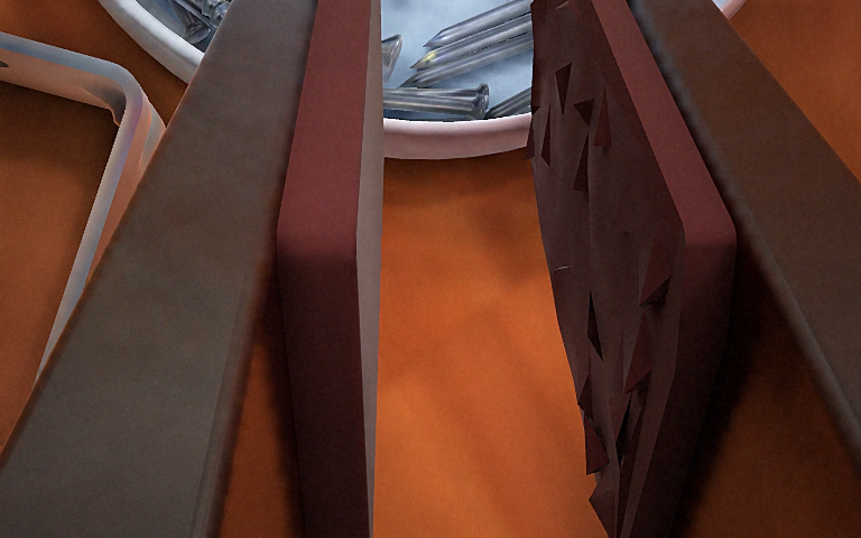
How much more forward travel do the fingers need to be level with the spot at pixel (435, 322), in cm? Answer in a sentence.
Along the gripper's pointing direction, the spot at pixel (435, 322) lies ahead of the fingertips by 1.8 centimeters.

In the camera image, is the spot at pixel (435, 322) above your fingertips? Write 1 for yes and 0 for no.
0.

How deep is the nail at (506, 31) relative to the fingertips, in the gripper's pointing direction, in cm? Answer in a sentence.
Along where the gripper points, the separation between its tips and the nail at (506, 31) is 3.9 centimeters.

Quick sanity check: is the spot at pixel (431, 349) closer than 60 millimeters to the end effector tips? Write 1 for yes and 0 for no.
1

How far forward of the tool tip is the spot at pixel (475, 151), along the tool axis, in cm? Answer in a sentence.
Only counting the approach direction, the spot at pixel (475, 151) is forward of the fingertip plane by 2.7 centimeters.

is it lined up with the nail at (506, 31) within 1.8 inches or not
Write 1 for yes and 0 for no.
1

